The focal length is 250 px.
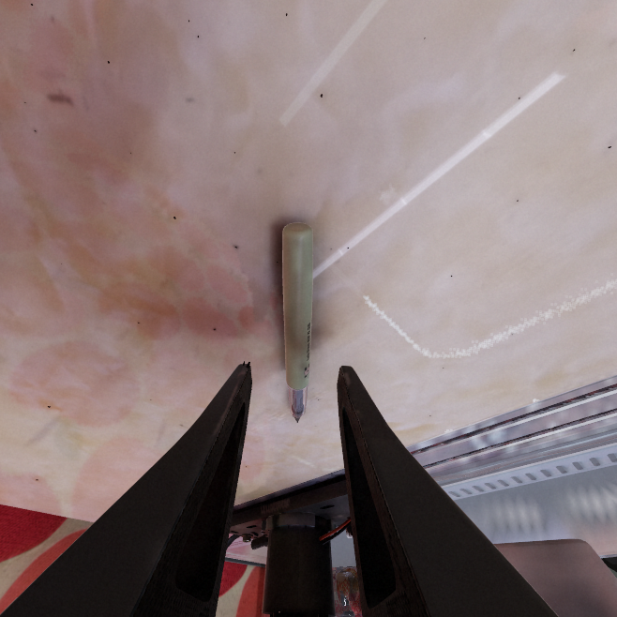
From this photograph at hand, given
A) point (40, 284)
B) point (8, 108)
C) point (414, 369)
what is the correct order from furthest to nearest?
point (414, 369), point (40, 284), point (8, 108)

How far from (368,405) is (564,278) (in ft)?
0.304

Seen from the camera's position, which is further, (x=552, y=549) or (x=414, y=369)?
(x=552, y=549)

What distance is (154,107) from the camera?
0.059 metres

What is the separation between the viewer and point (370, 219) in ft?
0.268

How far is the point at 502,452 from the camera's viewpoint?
8.01 inches

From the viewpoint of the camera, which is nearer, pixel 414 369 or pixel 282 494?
pixel 414 369

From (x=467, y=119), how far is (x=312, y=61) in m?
0.044

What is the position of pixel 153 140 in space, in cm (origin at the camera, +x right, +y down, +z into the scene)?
(-4.5, -4.9, 6.4)

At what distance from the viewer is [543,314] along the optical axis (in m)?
0.111

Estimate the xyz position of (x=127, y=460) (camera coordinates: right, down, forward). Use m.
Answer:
(-0.151, 0.123, 0.208)

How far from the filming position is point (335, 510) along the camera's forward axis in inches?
9.78

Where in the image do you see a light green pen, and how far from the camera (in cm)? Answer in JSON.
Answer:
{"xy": [297, 368], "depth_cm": 11.3}

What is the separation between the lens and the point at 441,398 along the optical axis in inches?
6.00

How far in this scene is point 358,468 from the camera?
0.088m

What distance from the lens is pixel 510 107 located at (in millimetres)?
63

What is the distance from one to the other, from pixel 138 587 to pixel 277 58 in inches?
4.11

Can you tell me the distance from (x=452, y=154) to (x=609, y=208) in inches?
2.30
